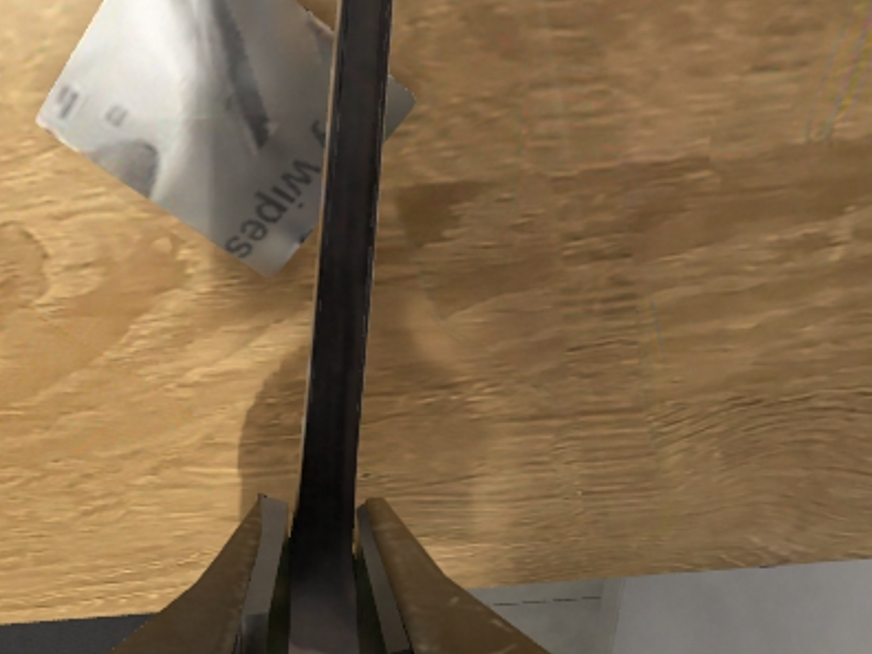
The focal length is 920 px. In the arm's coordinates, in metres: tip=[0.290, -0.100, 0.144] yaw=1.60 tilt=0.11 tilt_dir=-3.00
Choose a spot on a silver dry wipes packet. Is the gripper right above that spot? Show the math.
Silver dry wipes packet: pixel (186, 34)
Spot straight below the gripper: (317, 259)
Error right in the image: about -0.022 m
Error up in the image: about 0.047 m
Image right, in the arm's axes = (cos(yaw), sin(yaw)) = (cos(1.60), sin(1.60)) = (-0.029, 1.000)
Image up, in the arm's axes = (-sin(yaw), cos(yaw)) = (-1.000, -0.029)
Move = error right * image right + error up * image up = -0.022 * (-0.029, 1.000) + 0.047 * (-1.000, -0.029) = (-0.046, -0.023) m
Target = tip + move = (0.290, -0.100) + (-0.046, -0.023) = (0.244, -0.123) m
Distance to move = sqrt((-0.046)^2 + (-0.023)^2) = 0.051 m
Lined up (within 0.02 m)? 0.051 >= 0.02, so no
